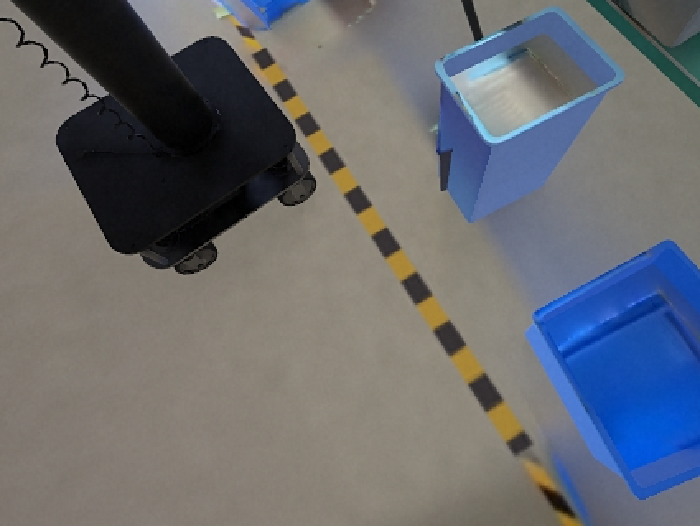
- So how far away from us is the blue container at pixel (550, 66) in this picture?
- 100 cm
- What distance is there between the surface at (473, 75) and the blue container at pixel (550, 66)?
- 20 cm
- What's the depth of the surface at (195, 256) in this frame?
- 141 cm
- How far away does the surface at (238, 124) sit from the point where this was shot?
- 122 cm
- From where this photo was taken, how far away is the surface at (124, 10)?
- 87 cm
